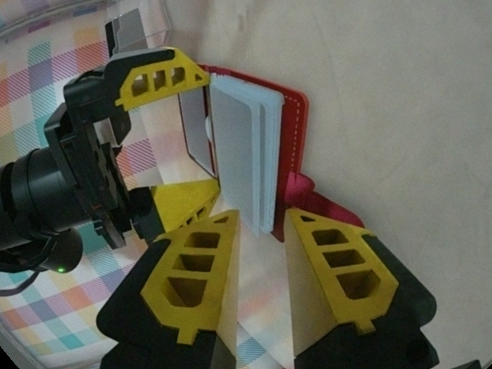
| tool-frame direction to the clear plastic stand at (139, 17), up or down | up |
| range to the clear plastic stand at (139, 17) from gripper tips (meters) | 0.23 |
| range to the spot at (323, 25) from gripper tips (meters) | 0.08 |
